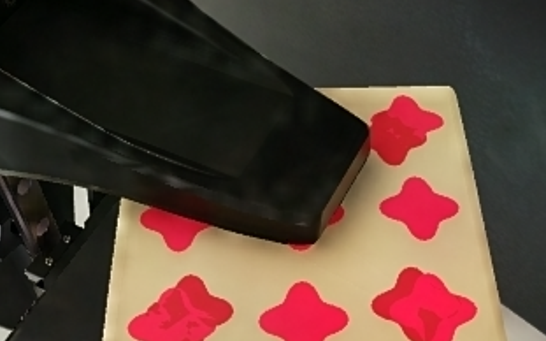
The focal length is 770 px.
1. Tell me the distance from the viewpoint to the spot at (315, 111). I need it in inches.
4.7
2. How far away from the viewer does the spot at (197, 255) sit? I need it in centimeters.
11.2
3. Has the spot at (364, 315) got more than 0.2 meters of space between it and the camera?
no
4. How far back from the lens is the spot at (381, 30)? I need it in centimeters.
38.4
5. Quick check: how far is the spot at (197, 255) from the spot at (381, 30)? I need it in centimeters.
29.1
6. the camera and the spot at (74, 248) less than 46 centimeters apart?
yes
